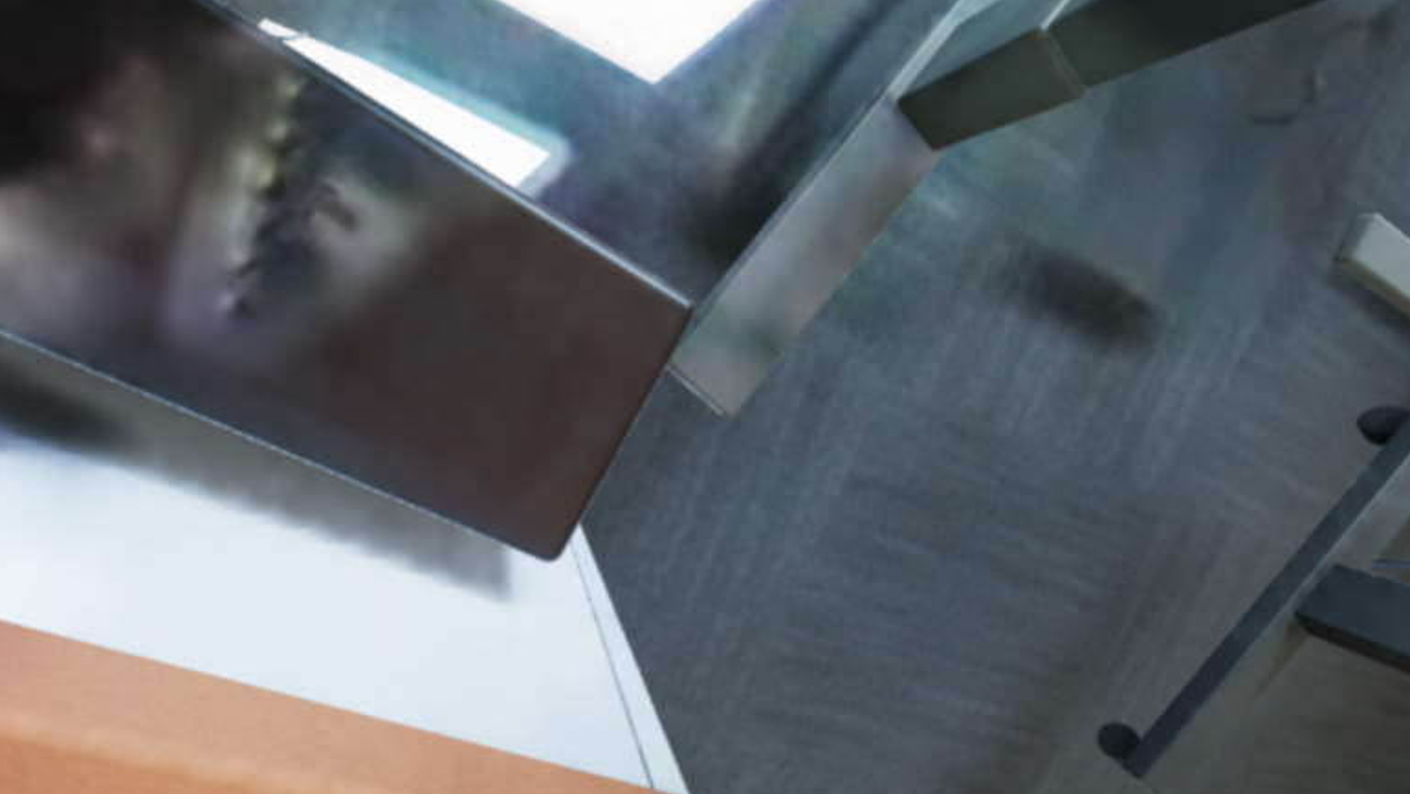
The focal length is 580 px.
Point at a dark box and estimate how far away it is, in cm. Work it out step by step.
Location: (176, 202)
Edge pixels: (8, 337), (220, 2)
Apparent size = √((220 - 8)² + (337 - 2)²) = 396 px
Physical size ≈ 15.7 cm
Distance = focal length × physical size / apparent size = 580 × 15.7 / 396 = 23.0 cm
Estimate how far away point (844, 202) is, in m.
0.464
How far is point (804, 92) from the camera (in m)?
0.696
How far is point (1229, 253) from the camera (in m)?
0.905
